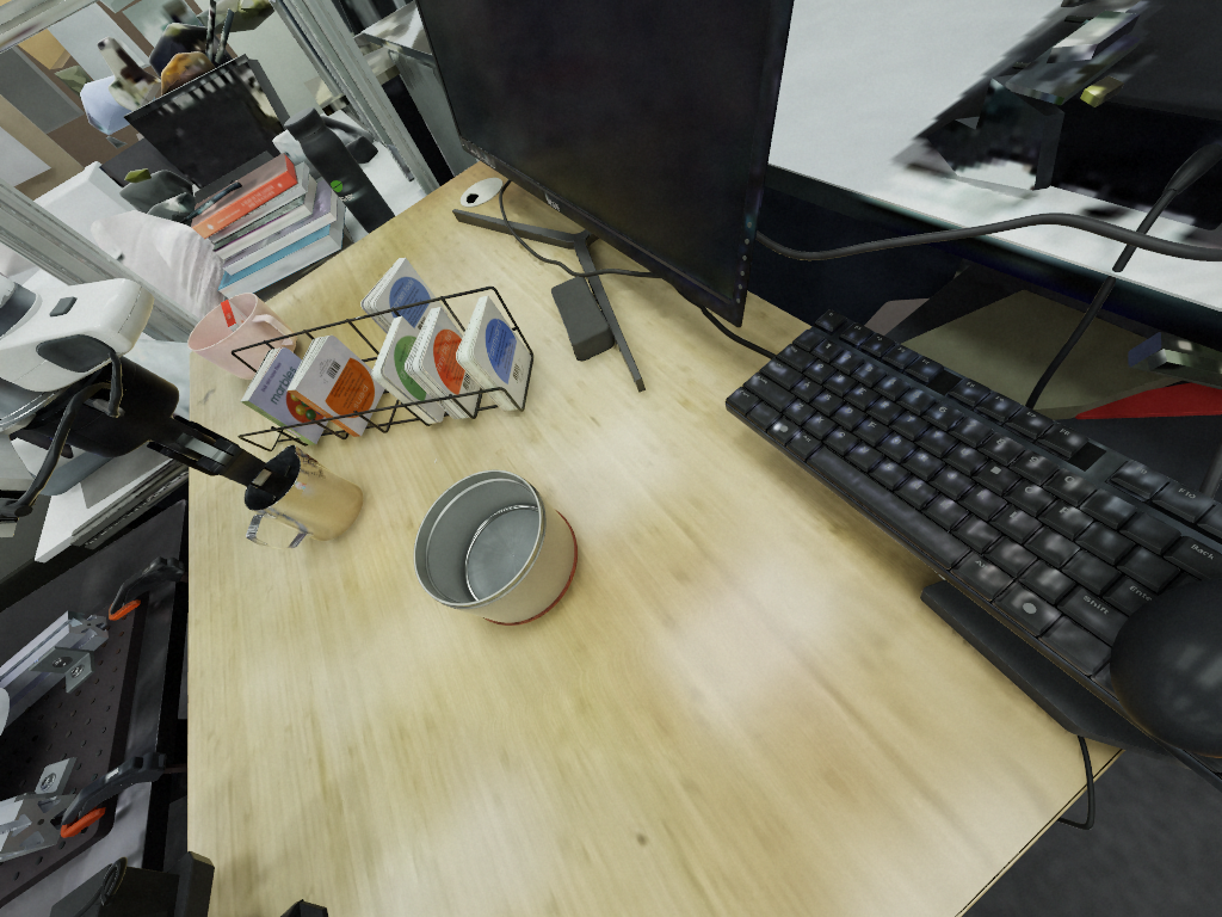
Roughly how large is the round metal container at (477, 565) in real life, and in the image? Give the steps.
Physical span ≈ 13.8 cm
Edges: (438, 498), (550, 610)
Apparent span = √((550 − 438)² + (610 − 498)²) = 158 px
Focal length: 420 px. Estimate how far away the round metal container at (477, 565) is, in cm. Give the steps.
Depth = focal length × physical span ÷ apparent span = 420 × 13.8 ÷ 158 = 36.7 cm
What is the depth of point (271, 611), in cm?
46.8
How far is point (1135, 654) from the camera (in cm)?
19.9
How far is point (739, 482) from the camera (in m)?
0.39
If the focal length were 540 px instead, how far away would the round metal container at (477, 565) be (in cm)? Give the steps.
Depth = focal length × physical span ÷ apparent span = 540 × 13.8 ÷ 158 = 47.2 cm
